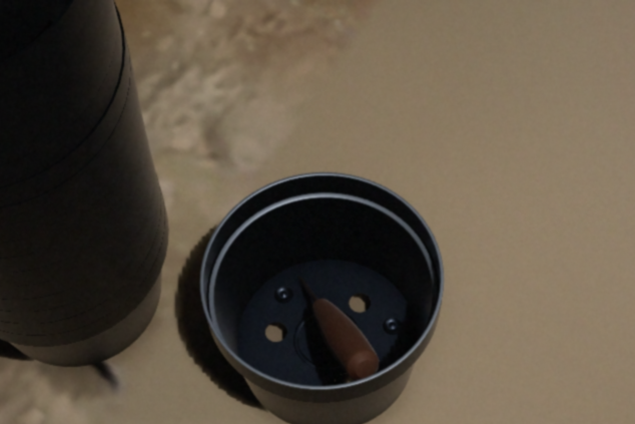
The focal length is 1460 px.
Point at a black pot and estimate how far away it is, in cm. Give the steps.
Pixel: (328, 218)
Opposite edges: (259, 401), (377, 183)
Apparent size = sqrt((377 - 259)^2 + (401 - 183)^2) = 248 px
Real size: about 15.1 cm
Distance from the camera = focal length * real size / apparent size = 1460 * 15.1 / 248 = 88.9 cm
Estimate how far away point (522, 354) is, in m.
0.95
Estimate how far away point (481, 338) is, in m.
0.95
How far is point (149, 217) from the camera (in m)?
0.82
